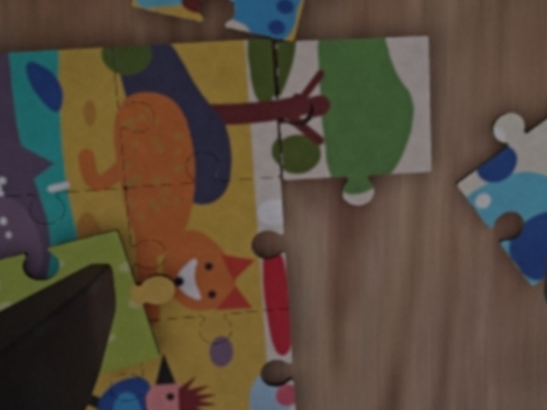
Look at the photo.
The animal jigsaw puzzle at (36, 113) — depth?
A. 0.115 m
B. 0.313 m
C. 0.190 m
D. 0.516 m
C

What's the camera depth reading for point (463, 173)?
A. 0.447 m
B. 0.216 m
B

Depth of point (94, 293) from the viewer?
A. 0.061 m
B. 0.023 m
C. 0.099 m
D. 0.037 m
C

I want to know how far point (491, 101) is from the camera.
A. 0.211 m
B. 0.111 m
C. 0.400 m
A

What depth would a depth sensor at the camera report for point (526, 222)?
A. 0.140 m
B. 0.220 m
B

